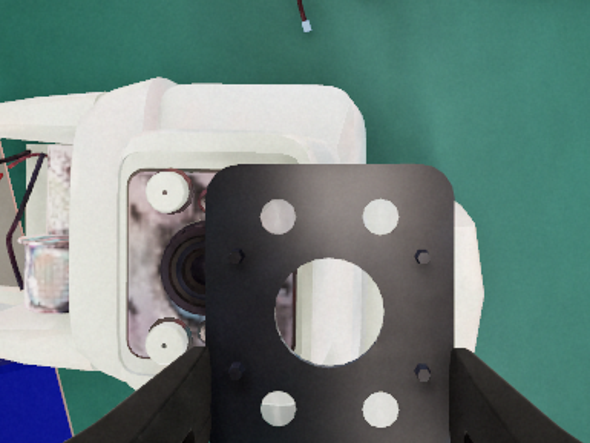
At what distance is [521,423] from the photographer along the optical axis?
7.8cm

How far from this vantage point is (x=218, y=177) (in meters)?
0.112

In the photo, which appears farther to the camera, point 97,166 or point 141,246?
point 97,166

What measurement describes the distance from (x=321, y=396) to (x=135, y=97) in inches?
4.22

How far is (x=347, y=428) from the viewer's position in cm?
11.4

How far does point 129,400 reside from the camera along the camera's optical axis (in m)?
0.088

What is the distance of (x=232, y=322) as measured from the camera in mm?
114

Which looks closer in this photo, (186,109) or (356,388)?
(356,388)

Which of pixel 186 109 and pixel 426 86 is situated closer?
pixel 186 109

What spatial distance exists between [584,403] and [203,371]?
20.4 cm

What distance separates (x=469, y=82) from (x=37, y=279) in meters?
0.174

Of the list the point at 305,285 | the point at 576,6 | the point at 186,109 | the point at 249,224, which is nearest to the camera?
the point at 249,224

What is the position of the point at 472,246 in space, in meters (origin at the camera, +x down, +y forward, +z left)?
(0.007, 0.186, -0.055)

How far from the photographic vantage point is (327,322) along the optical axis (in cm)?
15.5

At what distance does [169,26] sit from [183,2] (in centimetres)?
1.1

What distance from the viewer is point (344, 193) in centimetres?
11.1

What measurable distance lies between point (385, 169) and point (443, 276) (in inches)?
0.88

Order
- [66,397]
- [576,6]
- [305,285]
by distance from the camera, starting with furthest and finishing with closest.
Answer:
1. [66,397]
2. [576,6]
3. [305,285]

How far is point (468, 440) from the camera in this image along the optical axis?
100mm

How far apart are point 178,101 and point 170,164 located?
0.040m

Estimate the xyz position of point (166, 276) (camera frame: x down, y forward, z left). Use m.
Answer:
(0.012, 0.140, 0.029)

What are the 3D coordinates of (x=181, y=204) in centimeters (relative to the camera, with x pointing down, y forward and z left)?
(-0.4, 14.0, 2.6)

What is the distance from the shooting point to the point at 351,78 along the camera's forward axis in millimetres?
239
